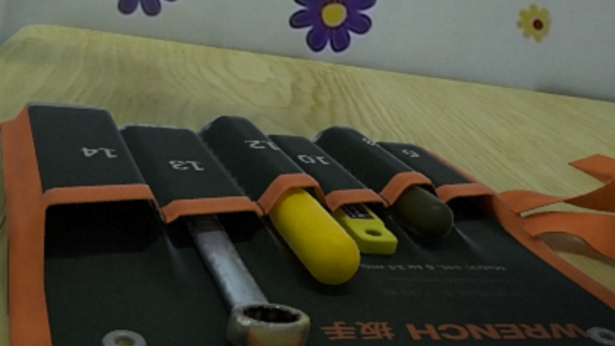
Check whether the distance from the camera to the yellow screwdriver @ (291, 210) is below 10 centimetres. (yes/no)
no
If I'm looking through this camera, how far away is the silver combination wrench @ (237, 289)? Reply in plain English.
I'd estimate 24.1 centimetres.
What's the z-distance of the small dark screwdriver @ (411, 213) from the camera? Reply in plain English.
The camera is 31.8 centimetres from the small dark screwdriver @ (411, 213).
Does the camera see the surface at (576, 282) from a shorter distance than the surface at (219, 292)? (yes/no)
no
